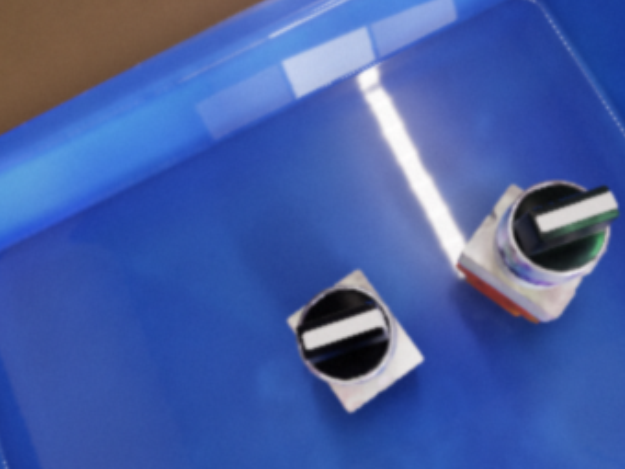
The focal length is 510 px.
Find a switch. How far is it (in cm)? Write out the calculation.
Location: (342, 319)
Edges: (310, 370), (391, 312)
Size in the image = sqrt((391 - 310)^2 + (370 - 312)^2) = 100 px
Physical size: about 2.7 cm
Distance from the camera = focal length * physical size / size in the image = 510 * 2.7 / 100 = 13.8 cm
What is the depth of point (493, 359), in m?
0.195
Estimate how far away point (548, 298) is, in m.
0.162
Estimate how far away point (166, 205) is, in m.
0.219
